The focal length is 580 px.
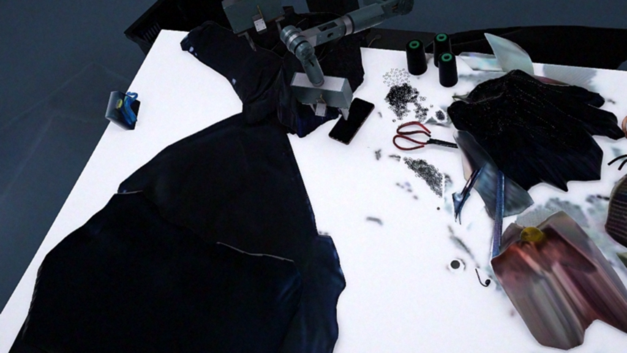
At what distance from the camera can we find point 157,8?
2.788 metres

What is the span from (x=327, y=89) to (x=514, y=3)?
5.730 feet

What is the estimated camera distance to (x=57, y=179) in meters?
2.947

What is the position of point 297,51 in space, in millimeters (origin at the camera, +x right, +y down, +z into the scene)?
(-39, -302, 1407)

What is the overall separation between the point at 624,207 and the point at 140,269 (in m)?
1.251

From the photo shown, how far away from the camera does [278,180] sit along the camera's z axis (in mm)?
1713

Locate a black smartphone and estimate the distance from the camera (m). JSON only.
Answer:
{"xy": [354, 119], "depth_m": 1.754}

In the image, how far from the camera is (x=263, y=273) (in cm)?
152.6

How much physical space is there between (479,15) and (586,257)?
72.08 inches

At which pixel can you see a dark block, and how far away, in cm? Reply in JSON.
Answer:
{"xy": [128, 108], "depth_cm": 193.8}

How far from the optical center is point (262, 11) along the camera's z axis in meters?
1.589

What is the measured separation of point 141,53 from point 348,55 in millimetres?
1855

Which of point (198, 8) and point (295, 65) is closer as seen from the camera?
point (295, 65)

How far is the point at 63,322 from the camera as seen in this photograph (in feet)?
5.178

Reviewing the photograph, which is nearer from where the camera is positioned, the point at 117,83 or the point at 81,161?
the point at 81,161

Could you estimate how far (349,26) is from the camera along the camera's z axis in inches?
57.97

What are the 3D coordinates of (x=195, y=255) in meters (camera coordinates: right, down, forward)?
(-0.325, 0.218, 1.595)

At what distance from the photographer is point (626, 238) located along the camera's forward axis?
4.455 feet

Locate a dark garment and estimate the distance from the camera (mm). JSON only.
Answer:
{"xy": [259, 212], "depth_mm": 1665}

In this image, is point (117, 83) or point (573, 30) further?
point (117, 83)
